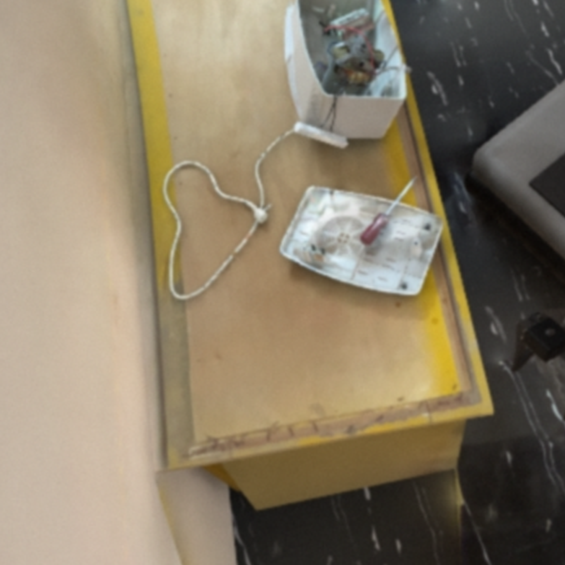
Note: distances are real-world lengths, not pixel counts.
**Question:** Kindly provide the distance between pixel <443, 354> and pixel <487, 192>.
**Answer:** 0.64 m

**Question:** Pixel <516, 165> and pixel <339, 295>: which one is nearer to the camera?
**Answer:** Pixel <339, 295>

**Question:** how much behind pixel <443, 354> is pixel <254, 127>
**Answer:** 0.21 m

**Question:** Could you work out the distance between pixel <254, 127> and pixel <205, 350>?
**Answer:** 0.40 m

